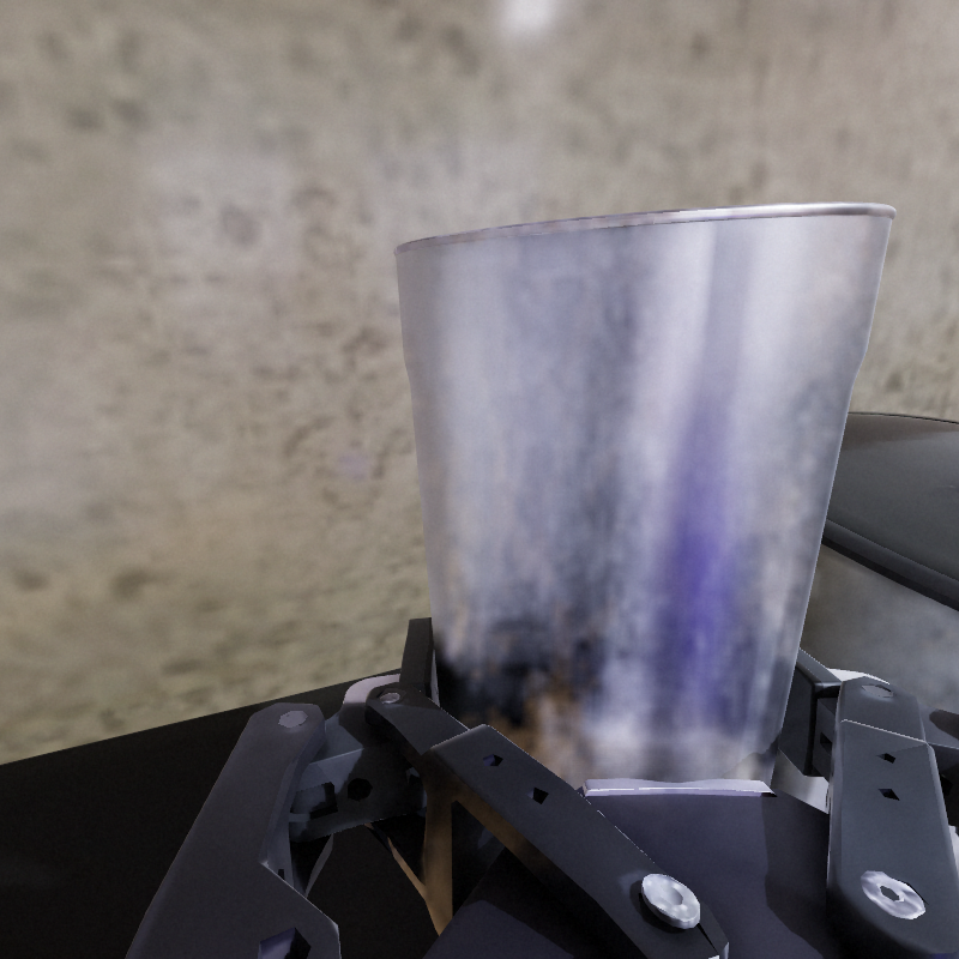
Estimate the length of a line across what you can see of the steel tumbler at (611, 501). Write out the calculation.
Real size: about 6.6 cm
Opposite edges: (422, 510), (831, 492)
Size in the image = sqrt((831 - 422)^2 + (510 - 492)^2) = 409 px
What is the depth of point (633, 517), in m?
0.079
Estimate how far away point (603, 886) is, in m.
0.062
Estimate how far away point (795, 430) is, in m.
0.077
